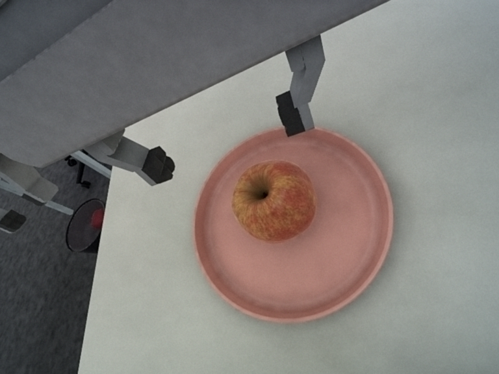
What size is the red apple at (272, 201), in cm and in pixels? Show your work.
True size ≈ 7.1 cm
Edges: (233, 215), (313, 188)
Size in pixels = √((313 - 233)² + (215 - 188)²) = 84 px
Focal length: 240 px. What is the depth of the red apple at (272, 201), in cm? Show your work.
Depth = focal length × true size / size in pixels = 240 × 7.1 / 84 = 20.3 cm
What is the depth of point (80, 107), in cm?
10.6
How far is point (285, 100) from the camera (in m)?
0.124
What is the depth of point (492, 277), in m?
0.176
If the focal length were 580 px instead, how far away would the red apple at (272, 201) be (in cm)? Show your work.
Depth = focal length × true size / size in pixels = 580 × 7.1 / 84 = 49.0 cm
